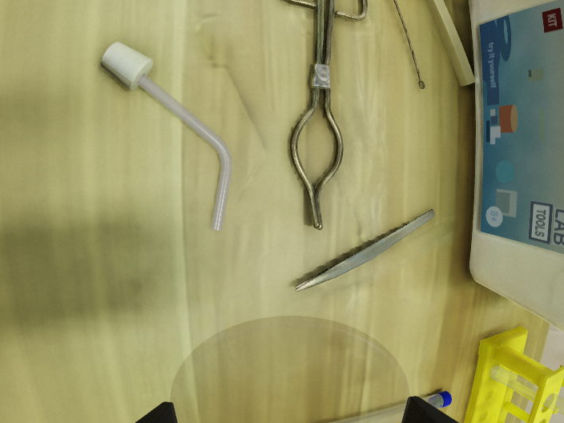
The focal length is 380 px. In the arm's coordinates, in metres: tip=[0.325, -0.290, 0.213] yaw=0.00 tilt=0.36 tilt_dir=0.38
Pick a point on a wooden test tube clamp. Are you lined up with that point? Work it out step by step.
Wooden test tube clamp: pixel (454, 46)
Going straight down, the gripper lands at: (211, 283)
Gap right in the picture: about 0.196 m
Gap up in the picture: about 0.183 m
Picture right, in the arm's axes = (cos(yaw), sin(yaw)) = (cos(0.00), sin(0.00)) = (1.000, 0.000)
Picture up, in the arm's axes = (-sin(yaw), cos(yaw)) = (0.000, 1.000)
Move = gap right * picture right + gap up * picture up = 0.196 * (1.000, 0.000) + 0.183 * (0.000, 1.000) = (0.196, 0.183) m
Goal = tip + move = (0.325, -0.290) + (0.196, 0.183) = (0.521, -0.107) m
Distance to move = sqrt(0.196^2 + 0.183^2) = 0.268 m
Lined up (within 0.02 m)? 0.268 >= 0.02, so no
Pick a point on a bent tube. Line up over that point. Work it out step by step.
Bent tube: pixel (226, 158)
Going straight down, the gripper lands at: (211, 283)
Gap right in the picture: about 0.010 m
Gap up in the picture: about 0.079 m
Picture right, in the arm's axes = (cos(yaw), sin(yaw)) = (cos(0.00), sin(0.00)) = (1.000, 0.000)
Picture up, in the arm's axes = (-sin(yaw), cos(yaw)) = (0.000, 1.000)
Move = gap right * picture right + gap up * picture up = 0.010 * (1.000, 0.000) + 0.079 * (0.000, 1.000) = (0.010, 0.079) m
Goal = tip + move = (0.325, -0.290) + (0.010, 0.079) = (0.335, -0.211) m
Distance to move = sqrt(0.010^2 + 0.079^2) = 0.080 m
Lined up before moving (within 0.02 m)? 0.080 >= 0.02, so no
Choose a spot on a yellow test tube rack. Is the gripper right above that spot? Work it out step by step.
Yellow test tube rack: pixel (488, 393)
Going straight down, the gripper lands at: (211, 283)
Gap right in the picture: about 0.293 m
Gap up in the picture: about -0.160 m
Picture right, in the arm's axes = (cos(yaw), sin(yaw)) = (cos(0.00), sin(0.00)) = (1.000, 0.000)
Picture up, in the arm's axes = (-sin(yaw), cos(yaw)) = (0.000, 1.000)
Move = gap right * picture right + gap up * picture up = 0.293 * (1.000, 0.000) + (-0.160) * (0.000, 1.000) = (0.293, -0.160) m
Goal = tip + move = (0.325, -0.290) + (0.293, -0.160) = (0.618, -0.450) m
Distance to move = sqrt(0.293^2 + (-0.160)^2) = 0.334 m
Lined up (within 0.02 m)? 0.334 >= 0.02, so no
